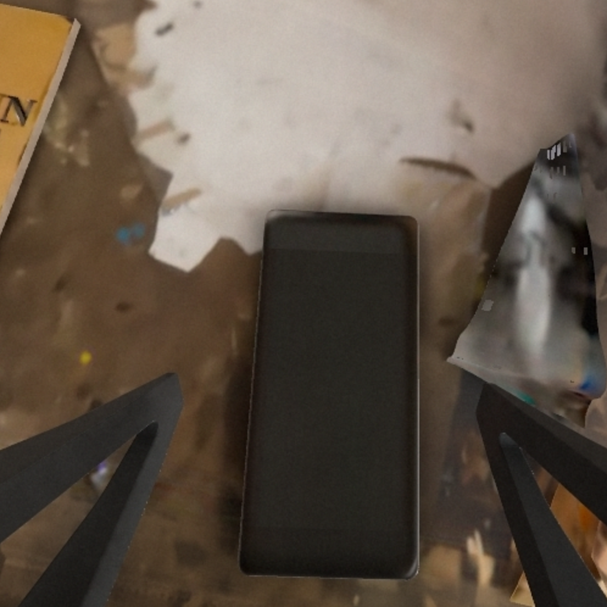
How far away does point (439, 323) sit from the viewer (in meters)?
0.164

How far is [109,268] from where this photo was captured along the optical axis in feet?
0.597

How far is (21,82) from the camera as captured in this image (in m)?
0.191

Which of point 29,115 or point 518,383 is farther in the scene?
point 29,115

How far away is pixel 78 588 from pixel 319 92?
0.725 feet

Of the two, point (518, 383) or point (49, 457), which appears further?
point (518, 383)

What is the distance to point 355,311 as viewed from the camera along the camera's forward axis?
155 mm

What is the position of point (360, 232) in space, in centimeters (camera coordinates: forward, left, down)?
(15.8, -3.0, -3.7)

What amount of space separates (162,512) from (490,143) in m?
0.260

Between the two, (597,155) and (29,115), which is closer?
(597,155)

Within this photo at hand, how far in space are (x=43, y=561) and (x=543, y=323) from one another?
0.256 metres

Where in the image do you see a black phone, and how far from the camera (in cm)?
(312, 295), 15.7 cm

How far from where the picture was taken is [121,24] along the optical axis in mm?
196

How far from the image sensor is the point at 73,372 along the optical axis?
17.8cm

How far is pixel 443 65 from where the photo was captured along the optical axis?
17.6cm

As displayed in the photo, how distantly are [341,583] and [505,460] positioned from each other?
0.117 metres

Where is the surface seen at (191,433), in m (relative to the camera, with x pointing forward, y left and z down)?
(0.170, 0.053, 0.063)

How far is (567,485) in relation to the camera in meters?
0.065
